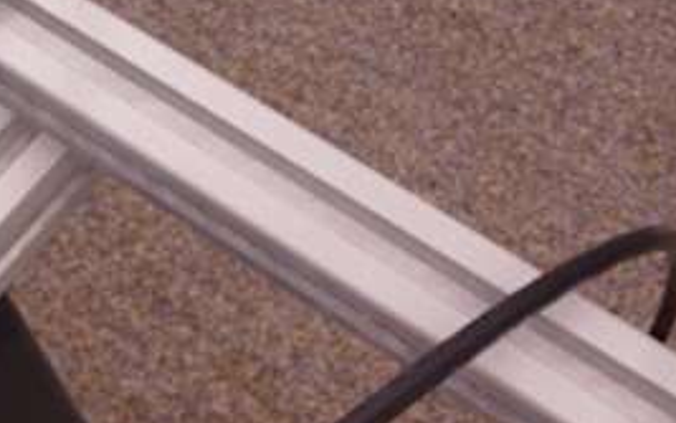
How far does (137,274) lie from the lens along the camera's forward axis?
80.0 cm

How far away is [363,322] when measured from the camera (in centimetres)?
22.1

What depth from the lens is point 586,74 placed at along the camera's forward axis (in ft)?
2.802

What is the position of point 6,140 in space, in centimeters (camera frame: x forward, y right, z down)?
(25.6, -6.3, -1.3)

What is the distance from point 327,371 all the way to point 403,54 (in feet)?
0.721

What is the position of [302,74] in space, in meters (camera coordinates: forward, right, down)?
(0.862, -0.023, -0.087)

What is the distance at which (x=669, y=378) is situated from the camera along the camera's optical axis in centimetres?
20.1

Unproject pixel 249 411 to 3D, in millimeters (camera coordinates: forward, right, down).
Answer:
(758, -50, 112)

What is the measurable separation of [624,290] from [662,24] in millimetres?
189

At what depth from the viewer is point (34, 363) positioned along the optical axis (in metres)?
0.355

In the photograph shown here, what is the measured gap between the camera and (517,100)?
84.7 cm

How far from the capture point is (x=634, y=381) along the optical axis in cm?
20.6

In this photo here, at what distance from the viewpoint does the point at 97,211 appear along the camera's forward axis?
0.821 meters

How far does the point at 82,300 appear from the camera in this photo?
79.4 centimetres
